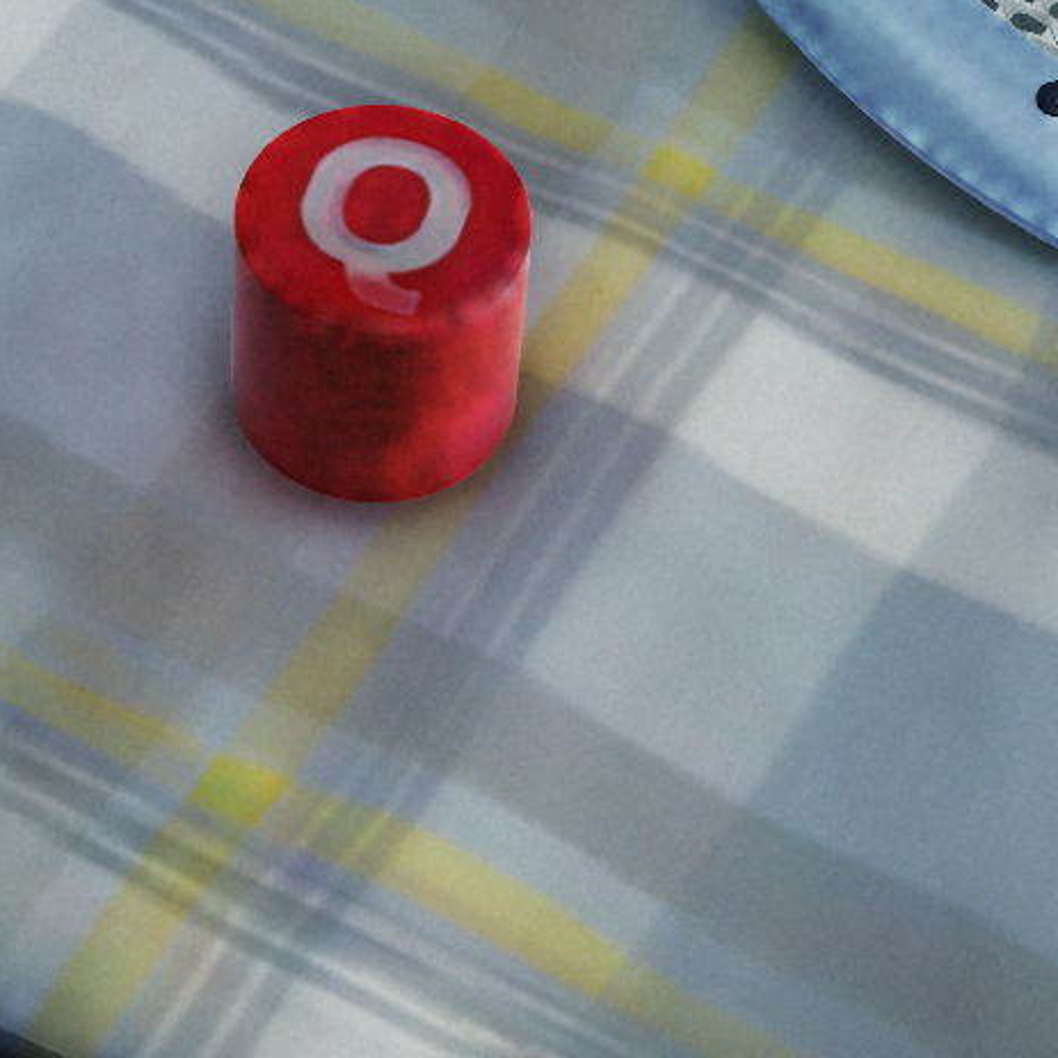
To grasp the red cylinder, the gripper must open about 0.03 metres.
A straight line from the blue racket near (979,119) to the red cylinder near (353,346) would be 0.08 metres long.
